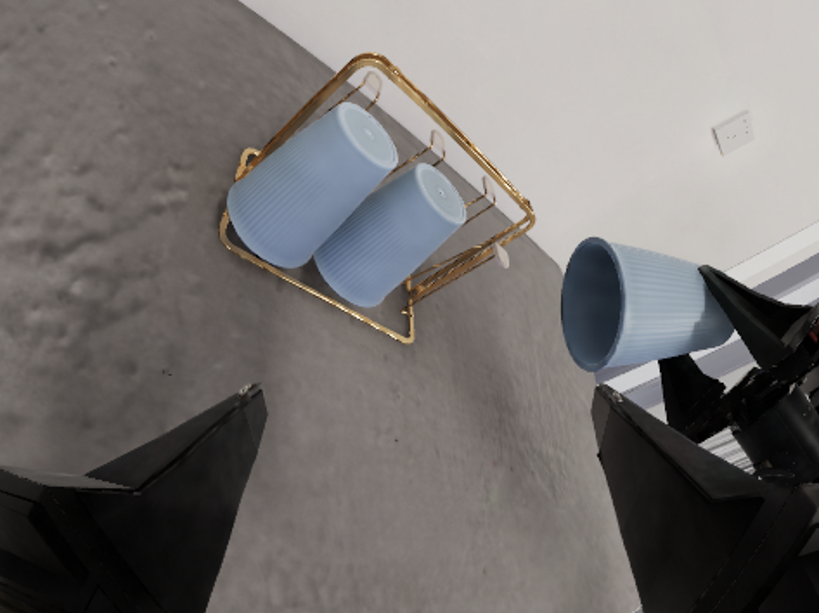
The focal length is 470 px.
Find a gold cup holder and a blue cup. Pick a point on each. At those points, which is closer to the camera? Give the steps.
Gold cup holder: pixel (376, 61), depth ≈ 29.7 cm
Blue cup: pixel (430, 208), depth ≈ 32.9 cm
Compare the depths: 29.7 < 32.9
Closer: gold cup holder
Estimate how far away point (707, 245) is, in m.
1.113
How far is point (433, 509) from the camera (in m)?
0.412
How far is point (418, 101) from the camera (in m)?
0.328
